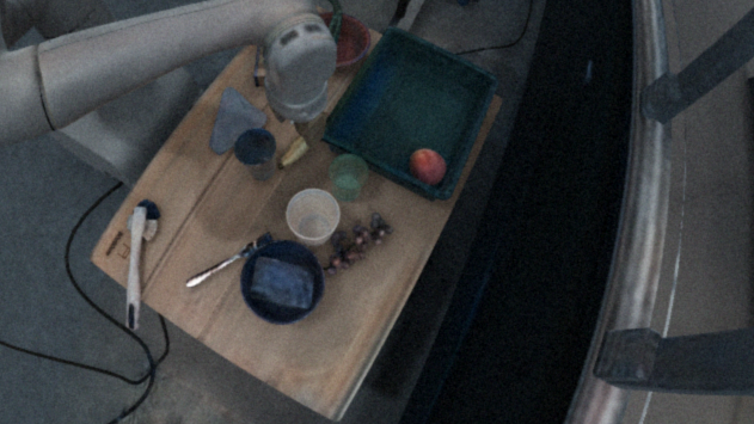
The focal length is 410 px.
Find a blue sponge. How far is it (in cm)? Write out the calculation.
Position in the image: (292, 281)
Endpoints: (253, 277), (312, 289)
Apparent span = √((312 − 253)² + (289 − 277)²) = 60 px
Actual span ≈ 10.2 cm
Depth = focal length × actual span / apparent span = 410 × 10.2 / 60 = 69.7 cm
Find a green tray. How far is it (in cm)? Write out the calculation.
Position in the image: (411, 75)
Endpoints: (351, 82), (474, 143)
Apparent span = √((474 − 351)² + (143 − 82)²) = 137 px
Actual span ≈ 26.9 cm
Depth = focal length × actual span / apparent span = 410 × 26.9 / 137 = 80.5 cm
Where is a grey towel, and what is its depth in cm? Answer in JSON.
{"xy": [231, 117], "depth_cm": 80.2}
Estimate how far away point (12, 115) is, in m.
0.260
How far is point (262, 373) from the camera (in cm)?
68.6
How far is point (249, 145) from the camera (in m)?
0.734
